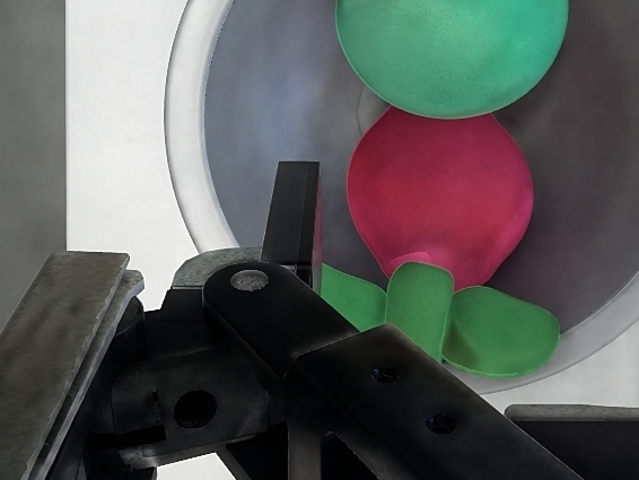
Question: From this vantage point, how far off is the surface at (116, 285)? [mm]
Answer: Maybe 112 millimeters.

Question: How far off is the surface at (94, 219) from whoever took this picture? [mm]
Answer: It's about 280 millimeters away.

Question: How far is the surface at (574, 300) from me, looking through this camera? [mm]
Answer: About 298 millimeters from the camera.

